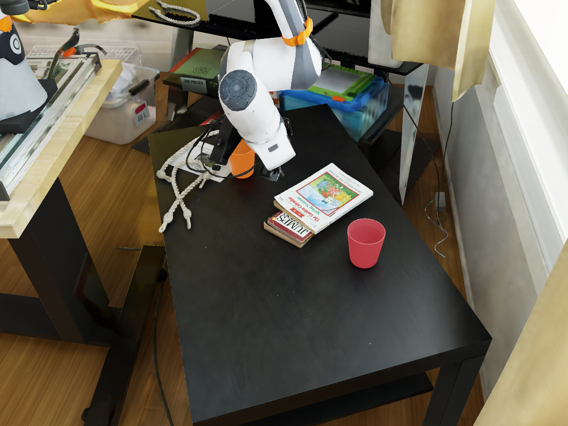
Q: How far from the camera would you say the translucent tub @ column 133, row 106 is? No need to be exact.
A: ~220 centimetres.
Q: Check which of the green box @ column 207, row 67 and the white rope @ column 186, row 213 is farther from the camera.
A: The green box.
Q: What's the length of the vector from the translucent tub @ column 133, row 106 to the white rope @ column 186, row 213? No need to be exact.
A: ~120 centimetres.
